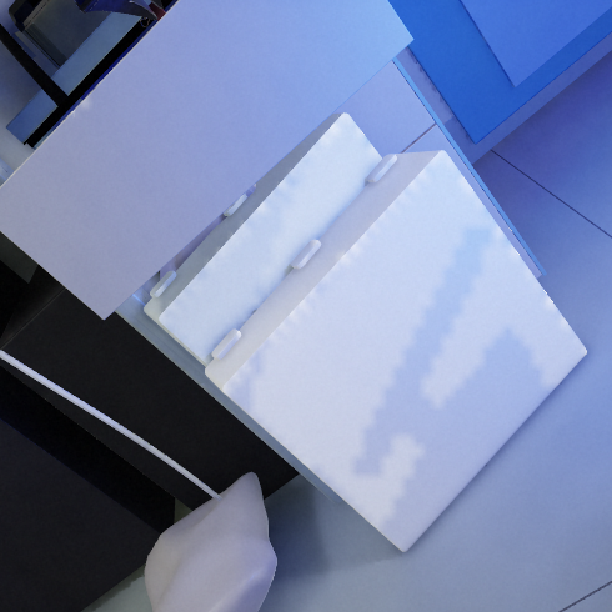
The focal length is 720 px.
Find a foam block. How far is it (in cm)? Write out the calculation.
Location: (415, 266)
Edges: (301, 462), (504, 233)
Size in pixels = sqrt((504 - 301)^2 + (462 - 233)^2) = 306 px
Actual size: about 33.7 cm
Distance from the camera = focal length * actual size / size in pixels = 720 * 33.7 / 306 = 79.3 cm
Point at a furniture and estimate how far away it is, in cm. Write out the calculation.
Location: (260, 56)
Edges: (131, 49), (254, 184)
Size in pixels = sqrt((254 - 131)^2 + (184 - 49)^2) = 183 px
Actual size: about 14.8 cm
Distance from the camera = focal length * actual size / size in pixels = 720 * 14.8 / 183 = 58.2 cm
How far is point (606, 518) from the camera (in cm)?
72.8
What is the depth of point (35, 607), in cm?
129.3
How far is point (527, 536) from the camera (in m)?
0.779
